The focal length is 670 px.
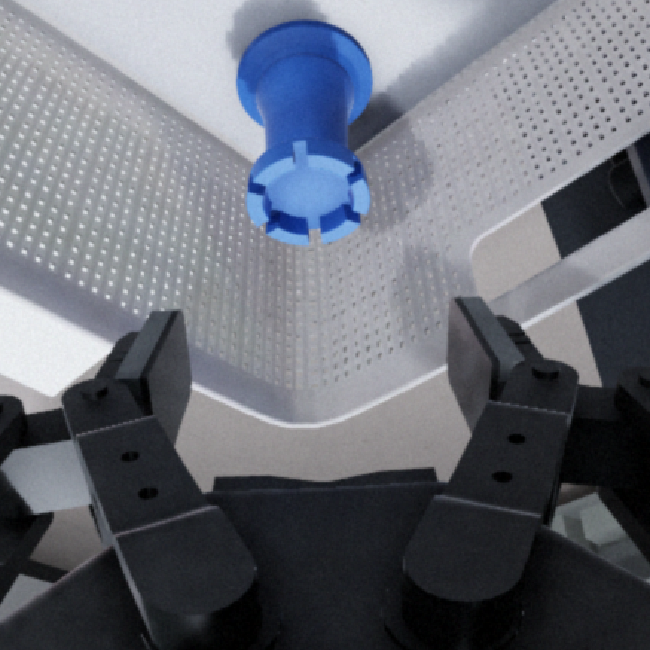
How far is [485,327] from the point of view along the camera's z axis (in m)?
0.134

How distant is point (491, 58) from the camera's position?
0.845 feet

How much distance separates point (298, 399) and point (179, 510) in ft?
0.611

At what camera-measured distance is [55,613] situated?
0.216ft

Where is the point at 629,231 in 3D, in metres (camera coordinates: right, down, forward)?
(0.094, -0.028, 0.189)

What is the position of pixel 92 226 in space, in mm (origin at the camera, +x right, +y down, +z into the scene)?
(-80, -33, 220)

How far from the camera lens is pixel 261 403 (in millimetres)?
250

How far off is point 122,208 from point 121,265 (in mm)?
24

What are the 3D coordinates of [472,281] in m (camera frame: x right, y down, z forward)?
(0.051, -0.015, 0.229)

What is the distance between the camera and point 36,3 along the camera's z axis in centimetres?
22.9

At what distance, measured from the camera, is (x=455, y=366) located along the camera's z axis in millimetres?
151

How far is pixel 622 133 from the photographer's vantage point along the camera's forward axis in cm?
20.0

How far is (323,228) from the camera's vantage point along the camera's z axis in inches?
9.21

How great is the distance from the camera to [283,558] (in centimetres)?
7.5

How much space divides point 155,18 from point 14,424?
19.6cm
